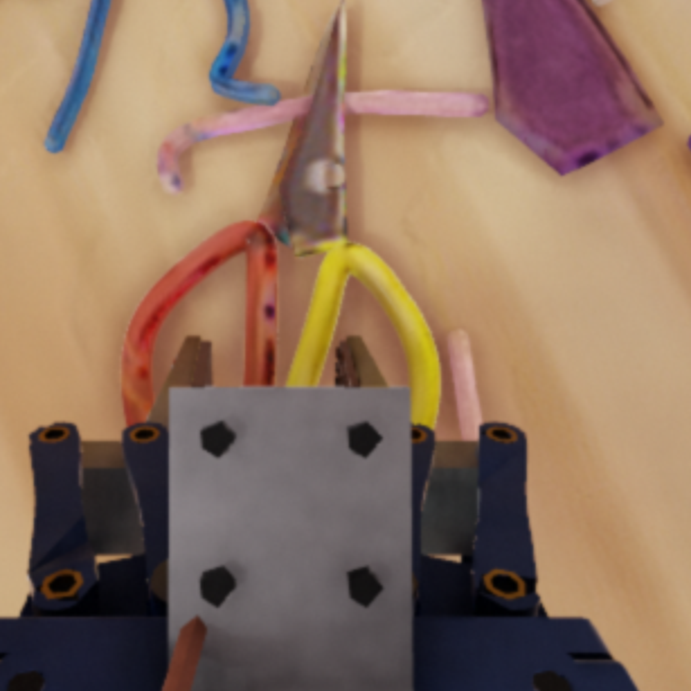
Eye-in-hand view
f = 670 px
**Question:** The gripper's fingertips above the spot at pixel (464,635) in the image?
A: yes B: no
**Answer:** A

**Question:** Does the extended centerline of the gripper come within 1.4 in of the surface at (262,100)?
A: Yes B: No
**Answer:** B

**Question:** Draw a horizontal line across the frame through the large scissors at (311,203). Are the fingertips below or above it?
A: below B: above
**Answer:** A

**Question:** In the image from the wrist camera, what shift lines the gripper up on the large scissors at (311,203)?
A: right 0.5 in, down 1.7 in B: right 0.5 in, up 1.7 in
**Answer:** B

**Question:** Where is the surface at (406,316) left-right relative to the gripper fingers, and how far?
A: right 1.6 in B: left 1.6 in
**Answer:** A

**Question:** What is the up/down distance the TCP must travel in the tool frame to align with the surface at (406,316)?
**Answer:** up 0.5 in

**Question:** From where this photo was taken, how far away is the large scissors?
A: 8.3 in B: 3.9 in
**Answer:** A

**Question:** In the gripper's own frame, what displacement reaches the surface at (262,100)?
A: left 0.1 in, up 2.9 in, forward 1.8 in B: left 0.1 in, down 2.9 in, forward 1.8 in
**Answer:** A

